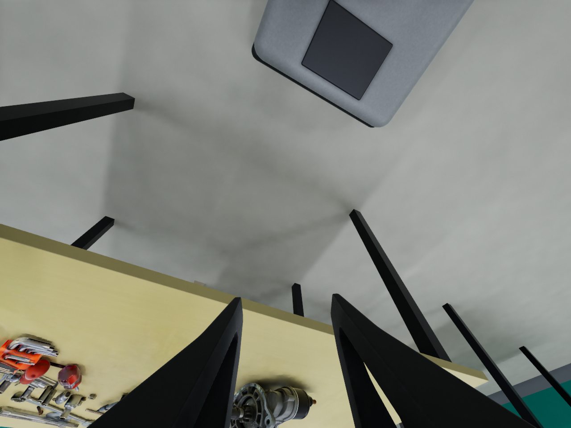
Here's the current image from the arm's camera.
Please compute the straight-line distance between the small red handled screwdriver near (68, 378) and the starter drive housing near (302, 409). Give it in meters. Roughly 0.423m.
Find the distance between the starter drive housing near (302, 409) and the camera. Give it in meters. Roughly 0.440m.
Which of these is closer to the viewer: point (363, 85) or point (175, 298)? Point (175, 298).
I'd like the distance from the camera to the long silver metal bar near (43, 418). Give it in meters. Roughly 0.508m.
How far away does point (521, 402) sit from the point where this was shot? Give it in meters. Roughly 1.061m.
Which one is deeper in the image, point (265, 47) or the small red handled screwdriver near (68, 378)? Point (265, 47).
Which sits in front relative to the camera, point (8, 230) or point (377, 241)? Point (8, 230).
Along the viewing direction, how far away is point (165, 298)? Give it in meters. Roughly 0.317m.
